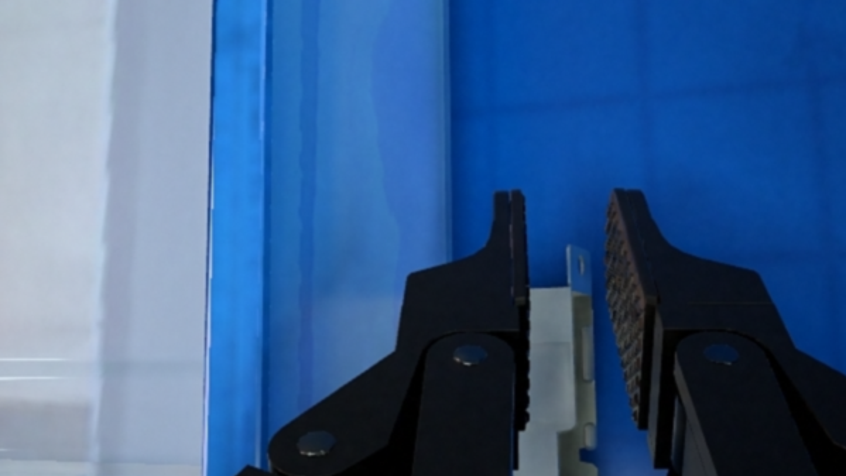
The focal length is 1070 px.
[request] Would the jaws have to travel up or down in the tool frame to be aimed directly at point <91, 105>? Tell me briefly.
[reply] Shift down.
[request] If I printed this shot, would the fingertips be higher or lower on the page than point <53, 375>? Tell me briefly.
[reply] In the shot, the fingertips appear higher than point <53, 375>.
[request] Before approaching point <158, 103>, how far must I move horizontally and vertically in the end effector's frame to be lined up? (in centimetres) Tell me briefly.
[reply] Go 9.2 centimetres to the left and 1.2 centimetres down.
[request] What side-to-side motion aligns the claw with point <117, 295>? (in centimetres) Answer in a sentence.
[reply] I need to move sideways to line up with point <117, 295>, and the move is 9.9 centimetres to the left.
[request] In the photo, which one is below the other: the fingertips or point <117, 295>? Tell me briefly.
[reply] In the photo, point <117, 295> is below the fingertips.
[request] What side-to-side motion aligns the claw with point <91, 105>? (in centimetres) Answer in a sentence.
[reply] I need to move sideways to line up with point <91, 105>, and the move is 11.1 centimetres to the left.
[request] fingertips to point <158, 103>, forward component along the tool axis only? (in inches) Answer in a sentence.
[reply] The approach depth from the fingertips to point <158, 103> is about 3.4 inches.
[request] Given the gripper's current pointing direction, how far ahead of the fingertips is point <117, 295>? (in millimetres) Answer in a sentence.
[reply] In the pointing direction, the distance still to close between the jaws and point <117, 295> is 61 millimetres.
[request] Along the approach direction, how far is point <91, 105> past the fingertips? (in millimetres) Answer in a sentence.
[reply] For the fingertips to be even with point <91, 105>, the arm must advance 91 millimetres.
